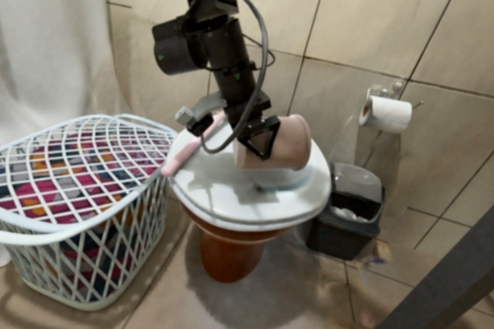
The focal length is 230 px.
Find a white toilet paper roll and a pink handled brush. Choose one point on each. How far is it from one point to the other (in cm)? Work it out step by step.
White toilet paper roll: pixel (389, 109), depth ≈ 63.7 cm
Pink handled brush: pixel (186, 150), depth ≈ 45.7 cm
Gap in the image plane ≈ 53.5 cm
Depth gap = 63.7 − 45.7 = 18.0 cm
Straight-line distance = √(gap in the image plane² + depth gap²) = √(53.5² + 18.0²) = 56.4 cm
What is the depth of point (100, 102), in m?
0.873
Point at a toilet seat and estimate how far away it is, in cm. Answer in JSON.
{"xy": [238, 226], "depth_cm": 37.3}
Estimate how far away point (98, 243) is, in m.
0.437
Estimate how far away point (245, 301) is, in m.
0.635
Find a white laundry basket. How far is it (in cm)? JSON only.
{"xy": [82, 304], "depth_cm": 53.4}
